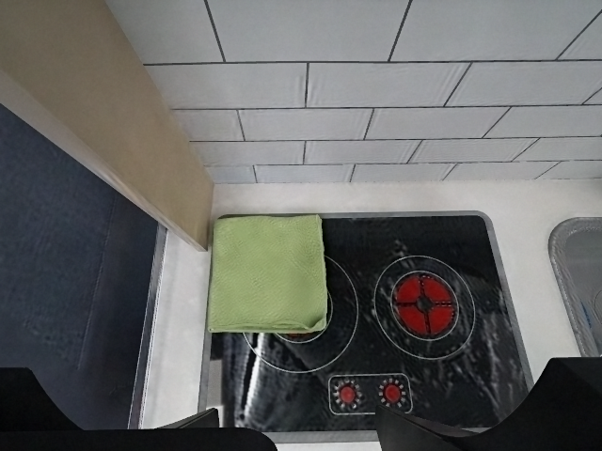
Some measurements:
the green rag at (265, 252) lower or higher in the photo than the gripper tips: higher
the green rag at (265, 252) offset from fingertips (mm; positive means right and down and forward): -29, -22, 147
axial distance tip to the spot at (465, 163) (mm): 179
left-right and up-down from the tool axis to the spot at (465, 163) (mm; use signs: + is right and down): 164, -100
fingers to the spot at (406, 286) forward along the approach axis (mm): 134
